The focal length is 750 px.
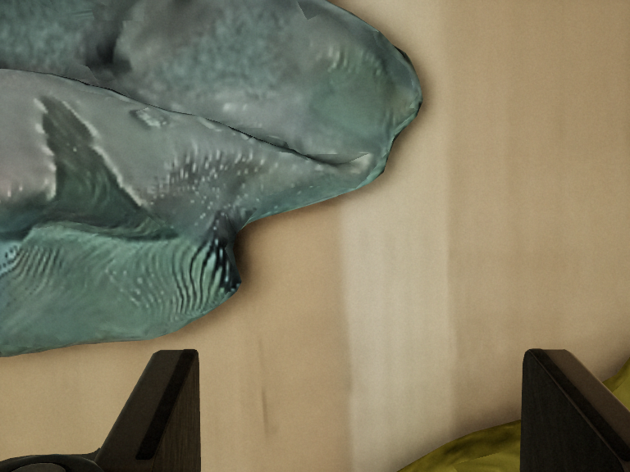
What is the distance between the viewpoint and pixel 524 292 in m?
0.181

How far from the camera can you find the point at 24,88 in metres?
0.179

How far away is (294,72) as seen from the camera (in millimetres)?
174

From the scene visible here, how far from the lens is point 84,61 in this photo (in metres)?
0.182

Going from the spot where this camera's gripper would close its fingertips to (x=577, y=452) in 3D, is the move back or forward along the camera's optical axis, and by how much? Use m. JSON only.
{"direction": "back", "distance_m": 0.026}

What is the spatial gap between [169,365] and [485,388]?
0.364 ft

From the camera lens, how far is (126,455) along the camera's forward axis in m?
0.072

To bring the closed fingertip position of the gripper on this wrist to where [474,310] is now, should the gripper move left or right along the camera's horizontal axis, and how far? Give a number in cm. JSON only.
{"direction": "right", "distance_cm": 3.2}

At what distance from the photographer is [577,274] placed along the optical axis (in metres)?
0.178

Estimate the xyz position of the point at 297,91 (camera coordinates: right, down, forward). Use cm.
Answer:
(-0.4, -3.4, 17.5)

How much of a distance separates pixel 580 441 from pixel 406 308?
0.343 ft

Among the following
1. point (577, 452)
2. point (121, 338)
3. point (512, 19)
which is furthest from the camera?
point (121, 338)

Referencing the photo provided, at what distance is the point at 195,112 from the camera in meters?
0.180

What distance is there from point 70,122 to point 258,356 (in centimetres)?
7.4

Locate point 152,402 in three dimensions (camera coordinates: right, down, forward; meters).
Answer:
(-0.018, 0.019, 0.084)

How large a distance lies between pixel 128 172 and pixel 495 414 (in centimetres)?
10.7

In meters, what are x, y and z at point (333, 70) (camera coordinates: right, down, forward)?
(0.004, -0.038, 0.172)

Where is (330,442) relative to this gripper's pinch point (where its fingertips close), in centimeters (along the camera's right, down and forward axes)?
(-0.2, 2.8, 8.7)

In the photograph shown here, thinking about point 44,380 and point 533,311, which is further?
point 44,380

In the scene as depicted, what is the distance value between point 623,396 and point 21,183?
0.486ft

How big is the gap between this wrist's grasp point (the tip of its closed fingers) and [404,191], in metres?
0.082

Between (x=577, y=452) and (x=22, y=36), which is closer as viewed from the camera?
(x=577, y=452)

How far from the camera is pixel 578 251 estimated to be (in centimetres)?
17.7

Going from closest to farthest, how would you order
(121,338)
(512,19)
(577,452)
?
(577,452) < (512,19) < (121,338)

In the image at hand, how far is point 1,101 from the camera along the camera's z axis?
0.180 meters

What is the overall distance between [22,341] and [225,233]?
0.063 meters

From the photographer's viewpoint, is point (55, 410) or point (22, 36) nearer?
point (22, 36)
